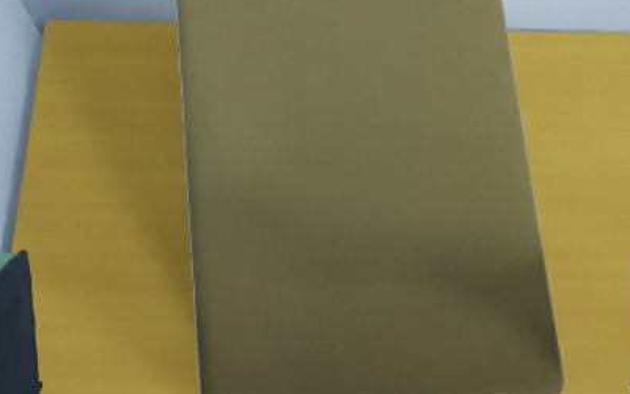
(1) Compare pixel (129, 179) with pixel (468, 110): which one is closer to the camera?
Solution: Pixel (468, 110).
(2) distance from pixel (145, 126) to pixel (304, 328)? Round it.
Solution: 25 centimetres.
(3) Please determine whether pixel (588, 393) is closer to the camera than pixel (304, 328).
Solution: No.
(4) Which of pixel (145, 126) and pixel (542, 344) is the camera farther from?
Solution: Pixel (145, 126).
